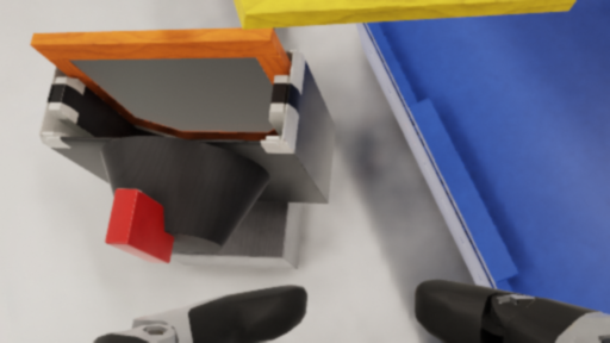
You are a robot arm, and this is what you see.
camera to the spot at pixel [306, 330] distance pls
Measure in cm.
41.6 cm.
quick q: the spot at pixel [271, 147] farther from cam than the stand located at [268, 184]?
No.
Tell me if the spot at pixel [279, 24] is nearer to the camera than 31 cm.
Yes.
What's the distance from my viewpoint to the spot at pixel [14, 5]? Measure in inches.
22.4 in.
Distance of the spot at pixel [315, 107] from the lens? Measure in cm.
35.1 cm.
